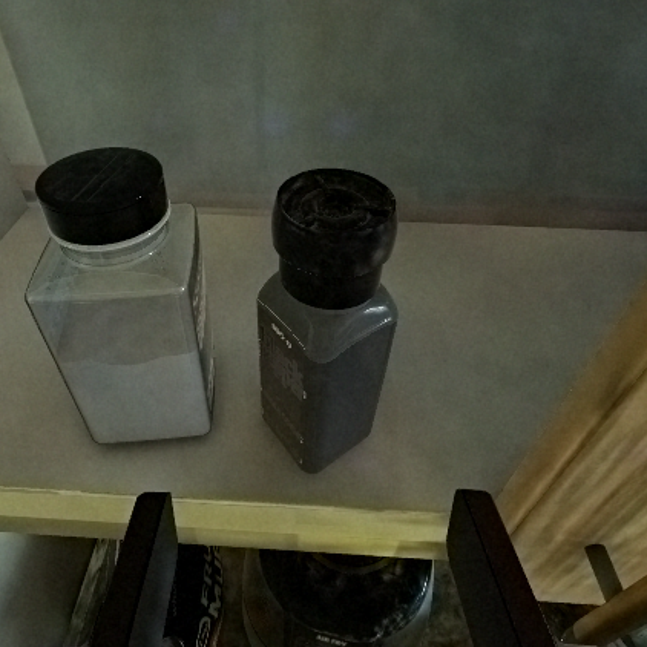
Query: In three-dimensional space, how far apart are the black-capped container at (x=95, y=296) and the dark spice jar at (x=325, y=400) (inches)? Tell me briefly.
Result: Estimated: 4.6 in.
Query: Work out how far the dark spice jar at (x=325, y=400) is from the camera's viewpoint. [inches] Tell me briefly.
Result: 9.1 in or so.
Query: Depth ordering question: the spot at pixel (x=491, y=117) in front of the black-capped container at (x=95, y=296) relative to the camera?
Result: No.
